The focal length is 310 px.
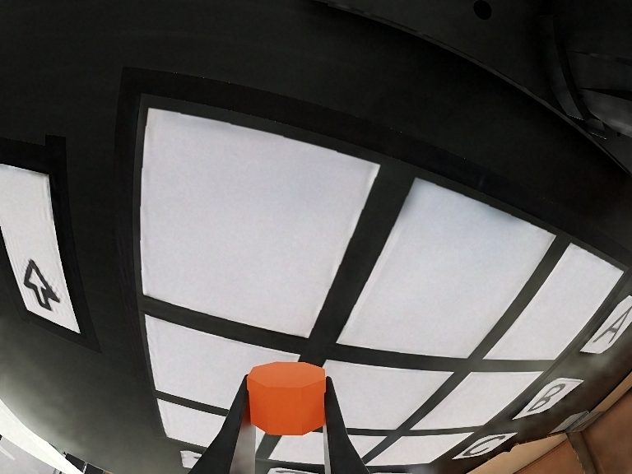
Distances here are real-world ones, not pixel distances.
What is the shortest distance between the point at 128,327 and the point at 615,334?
37.4 centimetres

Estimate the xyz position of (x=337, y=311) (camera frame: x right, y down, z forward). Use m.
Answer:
(0.010, 0.034, 0.140)

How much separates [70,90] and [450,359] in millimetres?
235

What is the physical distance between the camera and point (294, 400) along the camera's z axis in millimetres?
96

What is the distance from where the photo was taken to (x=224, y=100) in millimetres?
94

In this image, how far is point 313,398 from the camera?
0.326 ft

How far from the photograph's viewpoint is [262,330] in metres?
0.146

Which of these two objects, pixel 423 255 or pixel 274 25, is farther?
pixel 423 255

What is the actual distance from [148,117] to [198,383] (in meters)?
0.159

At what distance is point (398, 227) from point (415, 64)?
0.061 meters

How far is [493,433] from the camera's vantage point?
245mm

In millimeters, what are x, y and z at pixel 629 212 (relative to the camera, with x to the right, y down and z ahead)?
(185, -14, 115)

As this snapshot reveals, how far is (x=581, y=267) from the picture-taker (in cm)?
13.3

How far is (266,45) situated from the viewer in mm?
85

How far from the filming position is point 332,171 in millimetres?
107

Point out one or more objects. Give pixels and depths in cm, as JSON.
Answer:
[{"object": "label", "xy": [606, 333], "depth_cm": 16.8}, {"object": "orange block", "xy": [275, 397], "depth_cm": 9.6}]

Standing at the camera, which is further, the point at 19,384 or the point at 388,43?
the point at 19,384

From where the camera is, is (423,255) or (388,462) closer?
(423,255)
